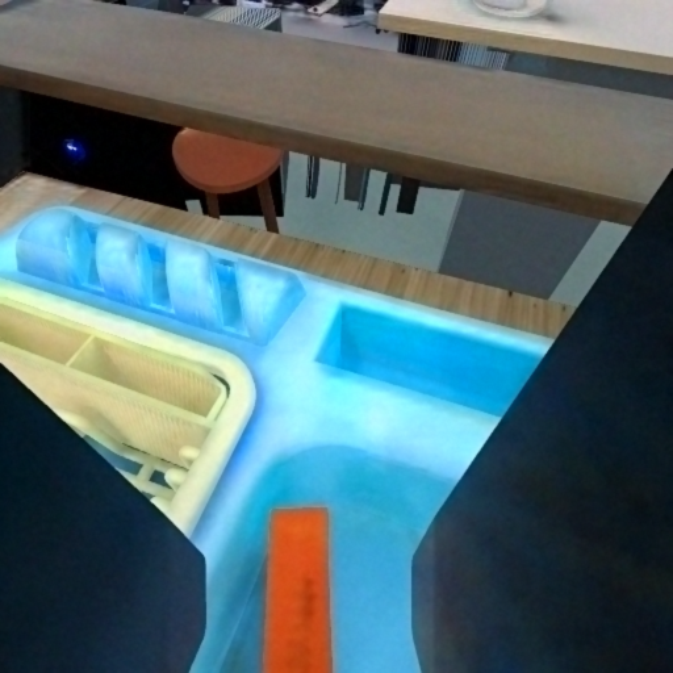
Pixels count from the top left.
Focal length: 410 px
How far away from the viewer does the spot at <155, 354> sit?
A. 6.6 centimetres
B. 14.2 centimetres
B. 14.2 centimetres
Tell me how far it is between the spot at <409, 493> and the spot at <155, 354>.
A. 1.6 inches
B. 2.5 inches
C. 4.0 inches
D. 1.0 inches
C. 4.0 inches
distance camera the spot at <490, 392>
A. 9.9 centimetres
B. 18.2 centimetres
B. 18.2 centimetres
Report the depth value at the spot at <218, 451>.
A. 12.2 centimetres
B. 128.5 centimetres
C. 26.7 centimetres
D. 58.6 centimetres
A. 12.2 centimetres
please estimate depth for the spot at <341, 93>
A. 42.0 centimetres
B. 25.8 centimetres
B. 25.8 centimetres
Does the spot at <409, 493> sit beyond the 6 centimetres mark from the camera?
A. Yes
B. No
A. Yes
